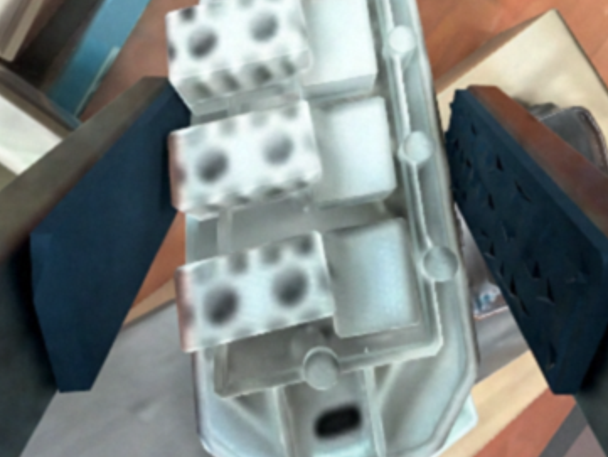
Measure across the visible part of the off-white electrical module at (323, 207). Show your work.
Physical span ≈ 4.9 cm
Edge pixels: (185, 230), (449, 187)
Span in the image = √((449 − 185)² + (230 − 187)²) = 267 px
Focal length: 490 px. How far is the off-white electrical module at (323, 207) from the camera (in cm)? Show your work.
Depth = focal length × physical span / span in the image = 490 × 4.9 / 267 = 9.0 cm
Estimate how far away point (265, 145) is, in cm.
7.3
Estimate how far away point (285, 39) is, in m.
0.077
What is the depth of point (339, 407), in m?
0.084
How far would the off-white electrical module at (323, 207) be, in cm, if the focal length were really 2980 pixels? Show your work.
Depth = focal length × physical span / span in the image = 2980 × 4.9 / 267 = 54.7 cm
